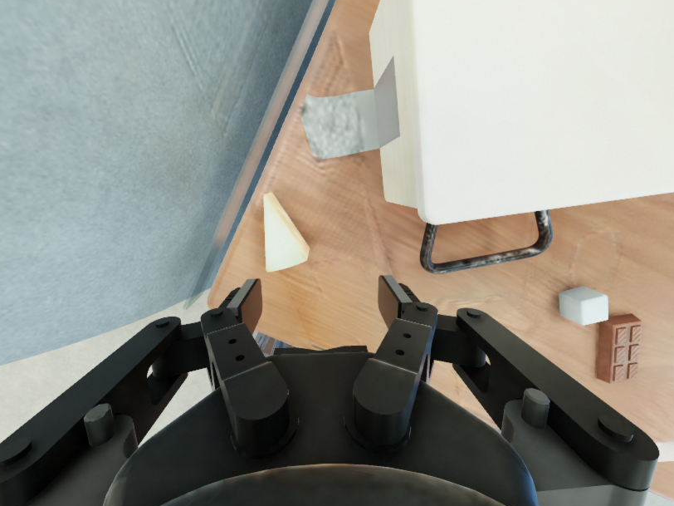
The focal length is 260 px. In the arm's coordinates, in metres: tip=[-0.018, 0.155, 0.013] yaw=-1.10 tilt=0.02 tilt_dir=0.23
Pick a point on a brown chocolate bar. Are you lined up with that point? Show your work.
Brown chocolate bar: pixel (622, 361)
Spot straight below the gripper: (319, 254)
Error right in the picture ≈ 0.292 m
Error up in the picture ≈ -0.112 m
Picture right, in the arm's axes = (cos(yaw), sin(yaw)) = (cos(-1.10), sin(-1.10)) = (0.454, -0.891)
Picture up, in the arm's axes = (-sin(yaw), cos(yaw)) = (0.891, 0.454)
Move = error right * picture right + error up * picture up = 0.292 * (0.454, -0.891) + (-0.112) * (0.891, 0.454) = (0.033, -0.311) m
Goal = tip + move = (-0.018, 0.155) + (0.033, -0.311) = (0.015, -0.156) m
Distance to move = sqrt(0.033^2 + (-0.311)^2) = 0.313 m
Lined up (within 0.02 m)? 0.313 >= 0.02, so no
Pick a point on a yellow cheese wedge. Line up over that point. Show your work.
Yellow cheese wedge: pixel (277, 246)
Spot straight below the gripper: (319, 254)
Error right in the picture ≈ -0.032 m
Error up in the picture ≈ 0.017 m
Picture right, in the arm's axes = (cos(yaw), sin(yaw)) = (cos(-1.10), sin(-1.10)) = (0.454, -0.891)
Picture up, in the arm's axes = (-sin(yaw), cos(yaw)) = (0.891, 0.454)
Move = error right * picture right + error up * picture up = -0.032 * (0.454, -0.891) + 0.017 * (0.891, 0.454) = (0.001, 0.036) m
Goal = tip + move = (-0.018, 0.155) + (0.001, 0.036) = (-0.017, 0.191) m
Distance to move = sqrt(0.001^2 + 0.036^2) = 0.036 m
Lined up already (within 0.02 m)? 0.036 >= 0.02, so no
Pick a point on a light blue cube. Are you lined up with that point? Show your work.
Light blue cube: pixel (582, 302)
Spot straight below the gripper: (319, 254)
Error right in the picture ≈ 0.231 m
Error up in the picture ≈ -0.045 m
Picture right, in the arm's axes = (cos(yaw), sin(yaw)) = (cos(-1.10), sin(-1.10)) = (0.454, -0.891)
Picture up, in the arm's axes = (-sin(yaw), cos(yaw)) = (0.891, 0.454)
Move = error right * picture right + error up * picture up = 0.231 * (0.454, -0.891) + (-0.045) * (0.891, 0.454) = (0.065, -0.226) m
Goal = tip + move = (-0.018, 0.155) + (0.065, -0.226) = (0.047, -0.071) m
Distance to move = sqrt(0.065^2 + (-0.226)^2) = 0.235 m
Lined up (within 0.02 m)? 0.235 >= 0.02, so no
